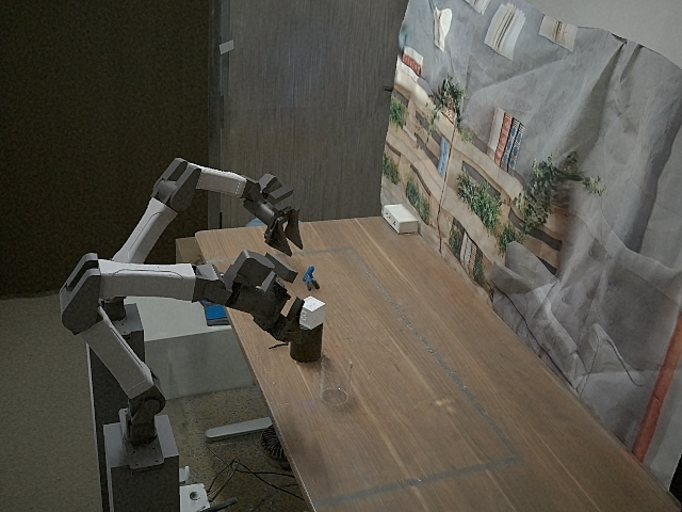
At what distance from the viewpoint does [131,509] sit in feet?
5.640

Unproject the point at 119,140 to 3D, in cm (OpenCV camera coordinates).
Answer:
(-99.5, -52.0, 361.9)

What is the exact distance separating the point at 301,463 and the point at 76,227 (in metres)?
2.422

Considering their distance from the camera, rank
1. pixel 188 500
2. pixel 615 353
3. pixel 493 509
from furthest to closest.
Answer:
pixel 188 500, pixel 615 353, pixel 493 509

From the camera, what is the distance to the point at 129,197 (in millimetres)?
3773

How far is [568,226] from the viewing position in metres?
1.981

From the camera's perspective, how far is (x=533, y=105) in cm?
201.9

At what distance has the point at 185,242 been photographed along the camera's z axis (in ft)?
12.344

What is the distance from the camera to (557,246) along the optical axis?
2.019 m

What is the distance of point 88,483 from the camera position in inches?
109.79

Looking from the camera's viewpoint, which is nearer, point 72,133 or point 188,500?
point 188,500

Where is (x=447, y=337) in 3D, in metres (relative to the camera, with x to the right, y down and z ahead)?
(0.287, 0.221, 2.179)

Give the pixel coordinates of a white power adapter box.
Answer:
(399, 219)

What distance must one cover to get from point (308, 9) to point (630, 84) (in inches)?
90.70

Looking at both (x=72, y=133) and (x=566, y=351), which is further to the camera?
(x=72, y=133)

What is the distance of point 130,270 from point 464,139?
116.9 cm

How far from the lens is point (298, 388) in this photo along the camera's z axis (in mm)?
1928

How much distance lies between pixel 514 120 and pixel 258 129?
2017 millimetres

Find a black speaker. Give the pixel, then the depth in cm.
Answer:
(311, 338), 198.8 cm

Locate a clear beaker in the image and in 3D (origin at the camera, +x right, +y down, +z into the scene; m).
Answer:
[337, 384], at (-0.009, 0.296, 1.851)
